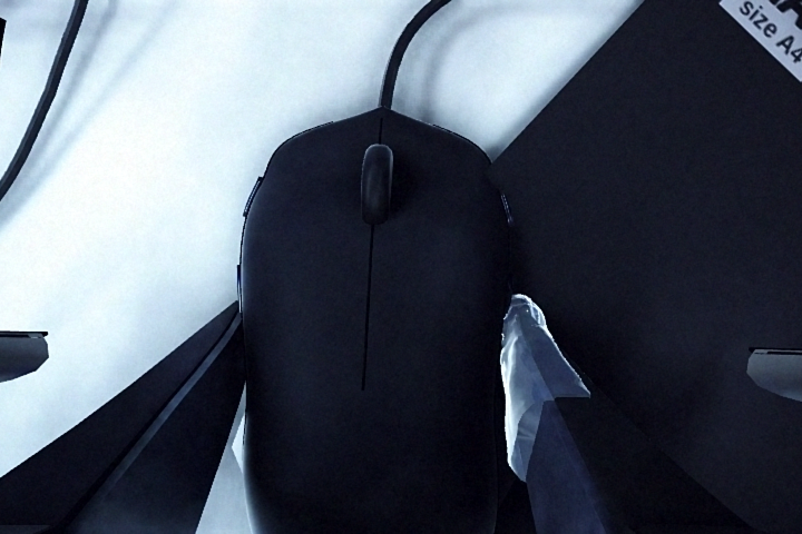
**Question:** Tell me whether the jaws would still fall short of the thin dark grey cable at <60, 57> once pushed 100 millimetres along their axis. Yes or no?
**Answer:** no

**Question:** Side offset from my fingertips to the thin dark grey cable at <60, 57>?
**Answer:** left 83 millimetres

